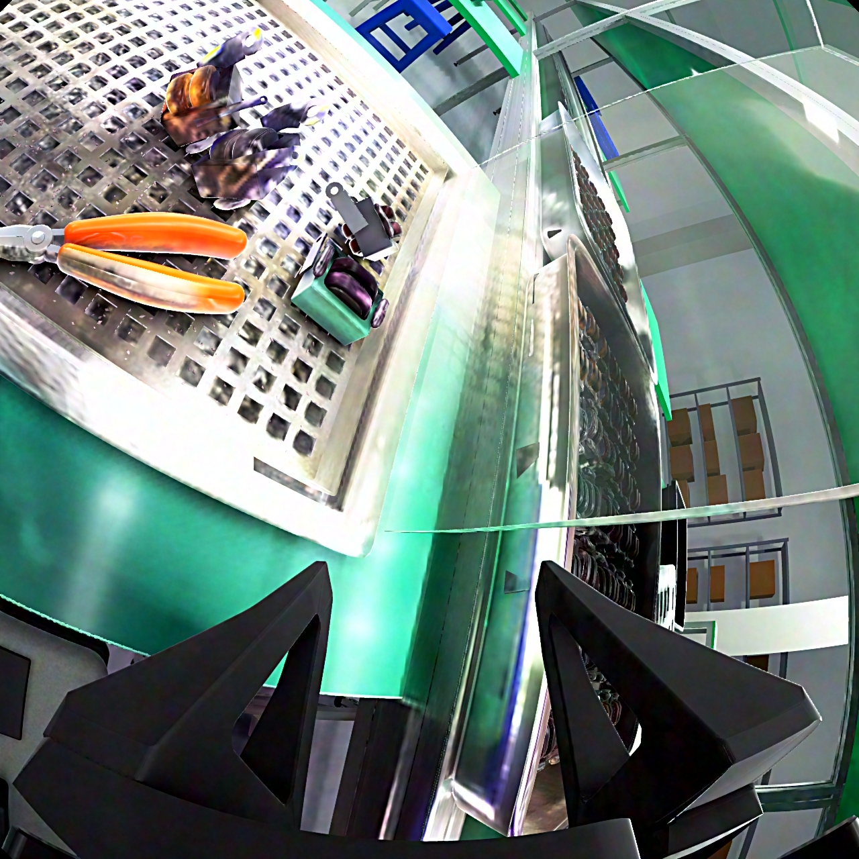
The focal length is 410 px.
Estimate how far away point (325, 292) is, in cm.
19.7
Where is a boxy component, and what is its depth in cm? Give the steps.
Position in the image: (346, 283)
Opposite edges: (313, 320), (363, 266)
Size in pixels = √((363 - 313)² + (320 - 266)²) = 74 px
Actual size ≈ 3.9 cm
Depth = focal length × actual size / size in pixels = 410 × 3.9 / 74 = 21.6 cm
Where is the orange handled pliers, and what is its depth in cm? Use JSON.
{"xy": [179, 294], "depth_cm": 14.4}
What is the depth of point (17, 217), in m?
0.096
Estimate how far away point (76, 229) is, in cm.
10.8
